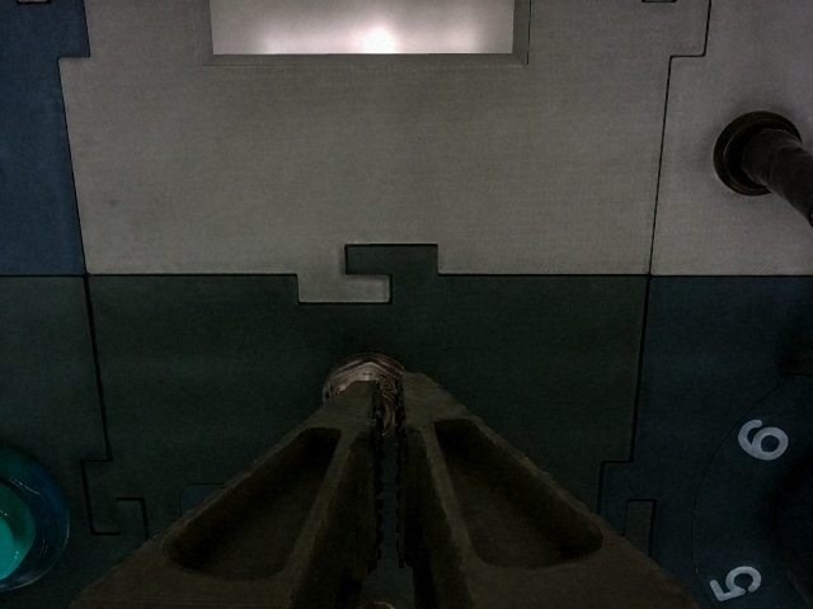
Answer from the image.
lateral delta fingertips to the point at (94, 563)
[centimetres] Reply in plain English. Lining my fingers up with the point at (94, 563) takes a sideways move of 6.0 centimetres left.
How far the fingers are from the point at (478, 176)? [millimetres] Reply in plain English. The point at (478, 176) sits 47 millimetres from the gripper's fingertips.
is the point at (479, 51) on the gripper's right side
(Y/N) Y
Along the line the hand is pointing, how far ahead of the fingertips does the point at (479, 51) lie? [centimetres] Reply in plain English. Moving straight along its axis, the tool tip reaches the level of the point at (479, 51) after 4.0 centimetres.
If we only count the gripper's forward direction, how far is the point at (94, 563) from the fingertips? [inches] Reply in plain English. To be level with the point at (94, 563), the gripper must still advance 0.7 inches.
